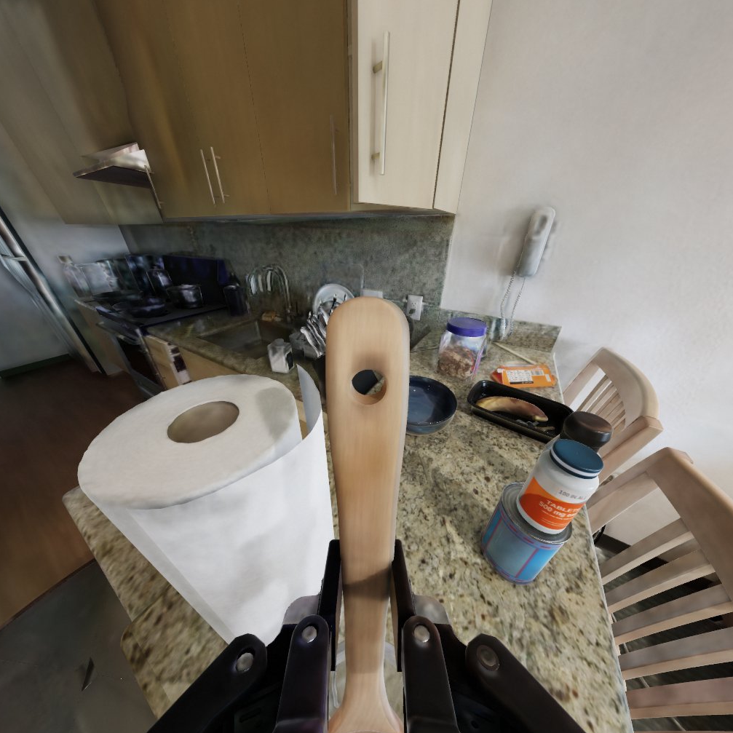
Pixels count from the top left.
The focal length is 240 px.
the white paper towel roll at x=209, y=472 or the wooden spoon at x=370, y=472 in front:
the wooden spoon
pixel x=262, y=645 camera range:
7 cm
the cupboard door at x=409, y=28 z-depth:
48 cm
